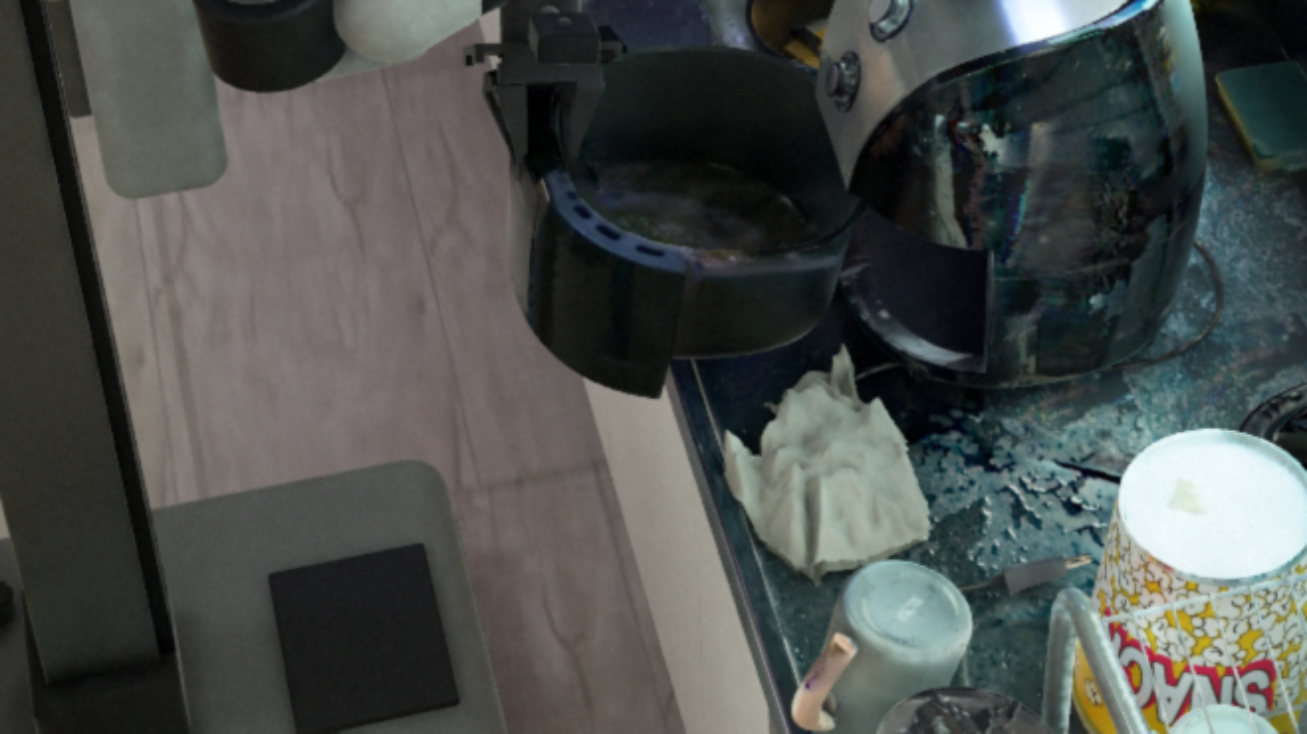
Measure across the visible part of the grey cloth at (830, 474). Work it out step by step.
True size ~ 12.8 cm
Opposite edges: (751, 526), (899, 430)
Apparent size = sqrt((899 - 751)**2 + (526 - 430)**2) = 176 px
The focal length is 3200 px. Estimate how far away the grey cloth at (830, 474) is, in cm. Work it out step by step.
Distance = focal length * true size / apparent size = 3200 * 12.8 / 176 = 232.7 cm
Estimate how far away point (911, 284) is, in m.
2.363
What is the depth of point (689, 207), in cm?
237.2
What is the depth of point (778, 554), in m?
2.211
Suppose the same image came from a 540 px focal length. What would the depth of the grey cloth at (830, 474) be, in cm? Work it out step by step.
Distance = focal length * true size / apparent size = 540 * 12.8 / 176 = 39.3 cm
